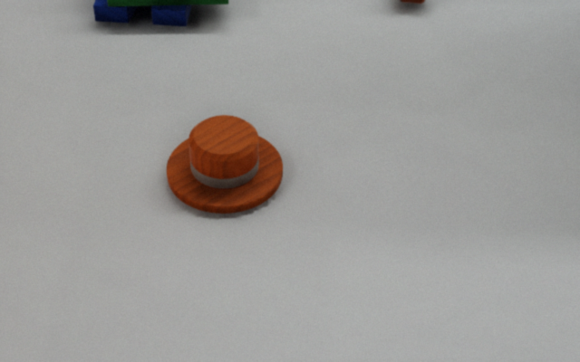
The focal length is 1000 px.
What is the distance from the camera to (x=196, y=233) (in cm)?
29.4

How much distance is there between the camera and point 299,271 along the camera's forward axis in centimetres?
28.4

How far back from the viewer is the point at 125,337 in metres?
0.266

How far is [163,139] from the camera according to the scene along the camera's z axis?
12.75 inches

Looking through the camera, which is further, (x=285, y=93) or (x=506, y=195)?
(x=285, y=93)

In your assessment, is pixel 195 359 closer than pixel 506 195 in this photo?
Yes

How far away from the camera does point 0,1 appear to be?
1.247 ft

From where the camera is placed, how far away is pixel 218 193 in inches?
11.86

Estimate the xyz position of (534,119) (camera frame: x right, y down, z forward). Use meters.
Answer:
(0.082, -0.021, 0.334)

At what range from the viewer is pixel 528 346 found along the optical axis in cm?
26.6

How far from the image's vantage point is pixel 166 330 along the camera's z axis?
0.268 metres

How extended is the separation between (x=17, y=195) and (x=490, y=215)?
0.143m

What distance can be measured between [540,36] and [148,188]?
15.9 centimetres

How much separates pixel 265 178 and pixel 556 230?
0.089 metres

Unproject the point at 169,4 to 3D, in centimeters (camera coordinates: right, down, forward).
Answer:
(-4.4, -6.4, 36.6)

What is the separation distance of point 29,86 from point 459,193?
0.492ft

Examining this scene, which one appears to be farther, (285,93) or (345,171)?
(285,93)
